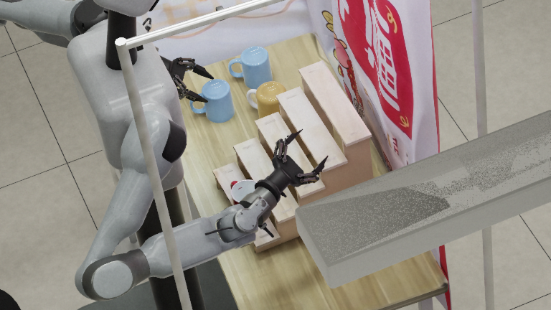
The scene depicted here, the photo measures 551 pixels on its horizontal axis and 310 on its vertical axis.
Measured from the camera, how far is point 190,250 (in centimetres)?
400.0

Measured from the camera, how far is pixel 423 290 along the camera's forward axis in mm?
4320

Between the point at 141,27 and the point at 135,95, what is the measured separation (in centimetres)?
76.5

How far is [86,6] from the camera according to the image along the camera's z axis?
4.256 meters

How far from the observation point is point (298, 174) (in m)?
4.179

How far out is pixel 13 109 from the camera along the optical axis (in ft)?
19.650

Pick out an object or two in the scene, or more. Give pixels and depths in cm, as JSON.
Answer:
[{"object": "light blue mug", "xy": [252, 59], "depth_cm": 480.6}]

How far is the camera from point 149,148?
11.663 feet

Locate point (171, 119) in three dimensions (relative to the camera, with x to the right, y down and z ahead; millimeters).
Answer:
(-237, -81, 4017)

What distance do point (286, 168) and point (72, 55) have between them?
571 mm

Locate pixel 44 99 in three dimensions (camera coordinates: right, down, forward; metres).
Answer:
(-0.787, -0.190, 6.005)

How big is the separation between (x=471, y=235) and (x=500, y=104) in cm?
56.0

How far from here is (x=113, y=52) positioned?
13.231 feet

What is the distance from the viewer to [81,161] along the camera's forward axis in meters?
5.786

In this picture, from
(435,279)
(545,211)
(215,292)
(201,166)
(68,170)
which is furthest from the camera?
(68,170)

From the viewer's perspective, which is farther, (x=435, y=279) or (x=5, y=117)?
(x=5, y=117)

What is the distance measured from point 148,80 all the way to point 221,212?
0.348 meters

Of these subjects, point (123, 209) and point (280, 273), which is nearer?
point (123, 209)
